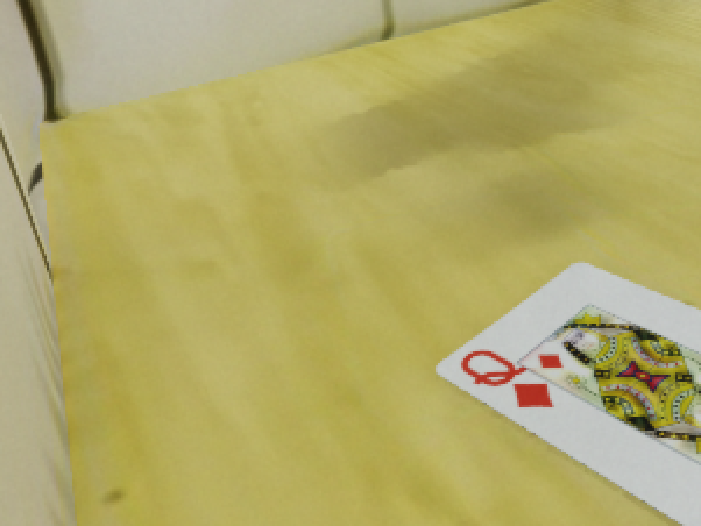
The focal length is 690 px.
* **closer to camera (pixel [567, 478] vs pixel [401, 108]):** pixel [567, 478]
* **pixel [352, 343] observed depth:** 19.8 centimeters
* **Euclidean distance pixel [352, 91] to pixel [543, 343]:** 24.3 centimeters
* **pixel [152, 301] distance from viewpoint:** 23.9 centimeters
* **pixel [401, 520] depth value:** 14.5 centimeters
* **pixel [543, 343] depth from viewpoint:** 17.7 centimeters
